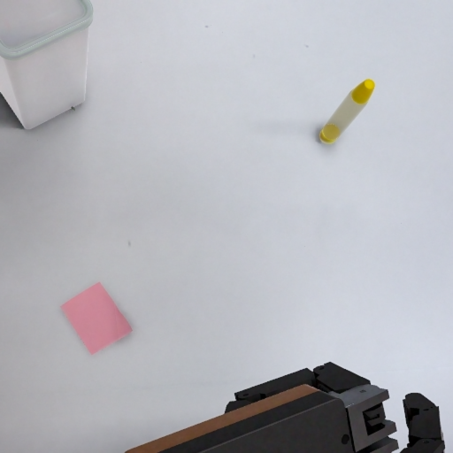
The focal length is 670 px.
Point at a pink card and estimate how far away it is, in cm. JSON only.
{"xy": [91, 304], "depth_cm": 72.6}
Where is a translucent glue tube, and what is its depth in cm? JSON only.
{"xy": [349, 109], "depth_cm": 75.0}
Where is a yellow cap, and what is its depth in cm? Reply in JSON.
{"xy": [361, 94], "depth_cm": 72.3}
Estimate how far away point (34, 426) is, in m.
0.681
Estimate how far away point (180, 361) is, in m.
0.728
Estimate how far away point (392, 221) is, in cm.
82.7
